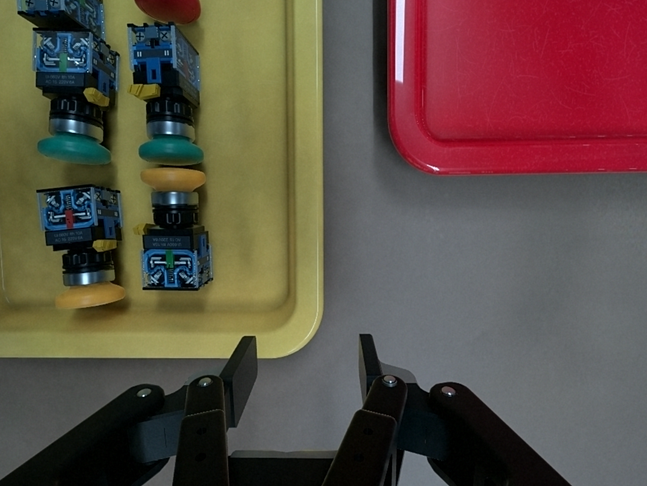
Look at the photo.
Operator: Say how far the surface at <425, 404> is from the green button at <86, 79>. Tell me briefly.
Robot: Looks like 255 millimetres.
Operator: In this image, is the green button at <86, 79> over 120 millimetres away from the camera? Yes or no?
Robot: yes
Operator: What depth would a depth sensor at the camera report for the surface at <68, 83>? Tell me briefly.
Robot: Roughly 205 millimetres.
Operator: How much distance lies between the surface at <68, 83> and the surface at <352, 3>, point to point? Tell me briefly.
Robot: Straight line: 191 millimetres.
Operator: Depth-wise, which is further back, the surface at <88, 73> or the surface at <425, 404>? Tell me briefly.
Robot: Looks like the surface at <88, 73>.
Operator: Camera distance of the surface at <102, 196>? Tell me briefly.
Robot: Close to 222 millimetres.
